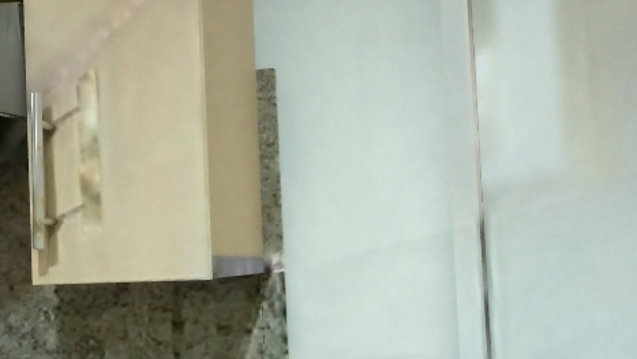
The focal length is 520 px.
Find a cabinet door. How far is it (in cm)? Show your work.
Pixel: (82, 45)
Edges: (27, 102), (205, 97)
Apparent size = sqrt((205 - 27)**2 + (102 - 97)**2) = 178 px
Actual size ~ 21.8 cm
Depth = focal length * actual size / apparent size = 520 * 21.8 / 178 = 63.7 cm
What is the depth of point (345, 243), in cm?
99.0
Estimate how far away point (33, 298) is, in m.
0.99
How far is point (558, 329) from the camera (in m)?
0.96
